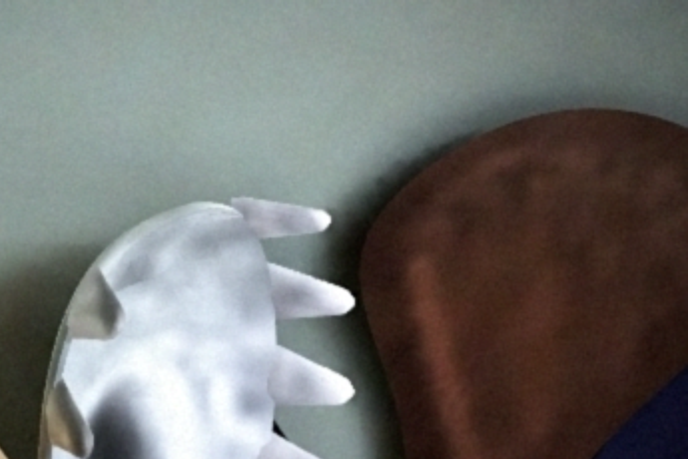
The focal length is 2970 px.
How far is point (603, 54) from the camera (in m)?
0.45
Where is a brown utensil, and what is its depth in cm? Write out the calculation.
Position in the image: (529, 242)
Edge pixels: (385, 373), (680, 373)
Apparent size = 680 − 385 = 295 px
True size ≈ 5.0 cm
Depth = focal length × true size ÷ apparent size = 2970 × 5.0 ÷ 295 = 50.3 cm
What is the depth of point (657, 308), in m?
0.48
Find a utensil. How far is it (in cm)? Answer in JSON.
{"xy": [192, 442], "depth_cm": 45.2}
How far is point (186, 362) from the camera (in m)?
0.45
